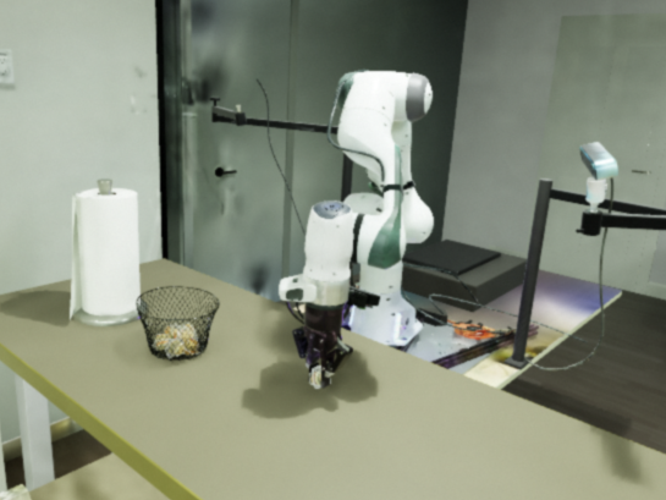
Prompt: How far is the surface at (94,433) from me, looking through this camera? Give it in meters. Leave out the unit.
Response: 1.03

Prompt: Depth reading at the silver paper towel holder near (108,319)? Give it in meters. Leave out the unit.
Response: 1.40

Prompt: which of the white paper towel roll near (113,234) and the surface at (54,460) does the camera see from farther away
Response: surface at (54,460)

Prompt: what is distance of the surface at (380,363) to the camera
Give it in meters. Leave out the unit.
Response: 1.29

